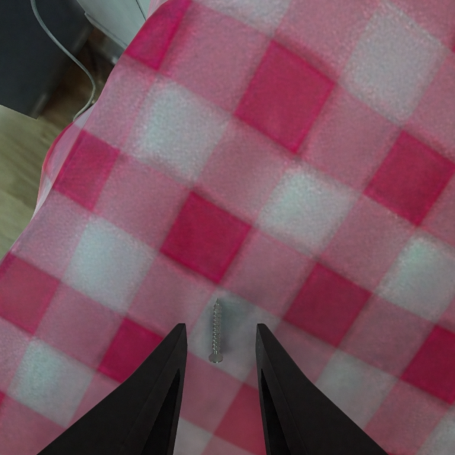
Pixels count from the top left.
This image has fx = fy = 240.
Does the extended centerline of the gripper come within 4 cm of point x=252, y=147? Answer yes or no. No
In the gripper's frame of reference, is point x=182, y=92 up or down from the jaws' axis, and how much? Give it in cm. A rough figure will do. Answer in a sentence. For the arm to point straight at point x=182, y=92, its up/down shift in the tool frame is 9 cm up.
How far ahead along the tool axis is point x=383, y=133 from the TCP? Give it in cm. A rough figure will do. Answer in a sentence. Along the gripper's pointing direction, point x=383, y=133 lies ahead of the fingertips by 3 cm.
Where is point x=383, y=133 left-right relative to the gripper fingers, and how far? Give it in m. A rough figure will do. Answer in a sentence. I need to move sideways to line up with point x=383, y=133, and the move is 0.07 m to the right.
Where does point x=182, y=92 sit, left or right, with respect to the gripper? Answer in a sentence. In the photo, point x=182, y=92 is found to the left of the gripper.
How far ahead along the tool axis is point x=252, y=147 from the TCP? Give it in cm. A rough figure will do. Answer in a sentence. The approach depth from the fingertips to point x=252, y=147 is about 3 cm.
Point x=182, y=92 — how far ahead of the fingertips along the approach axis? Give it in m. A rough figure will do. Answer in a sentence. Along where the gripper points, the separation between its tips and point x=182, y=92 is 0.04 m.
